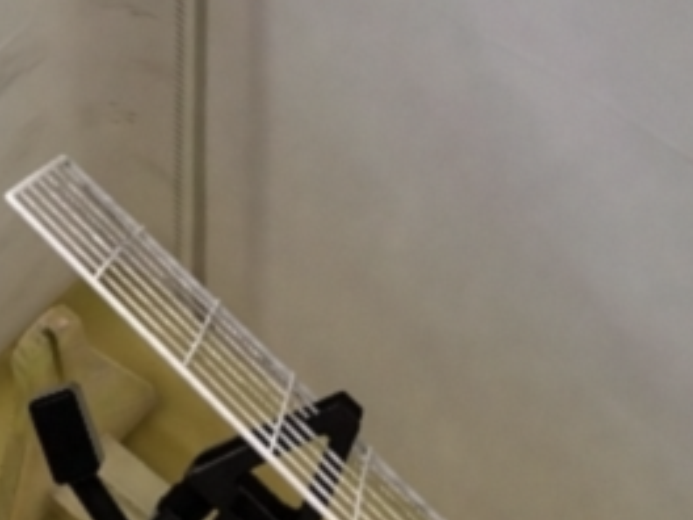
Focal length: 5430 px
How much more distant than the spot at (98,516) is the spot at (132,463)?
41 centimetres.
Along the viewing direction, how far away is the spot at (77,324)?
279 centimetres.
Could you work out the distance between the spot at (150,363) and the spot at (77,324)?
20 centimetres.
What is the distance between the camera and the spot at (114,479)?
293 centimetres.
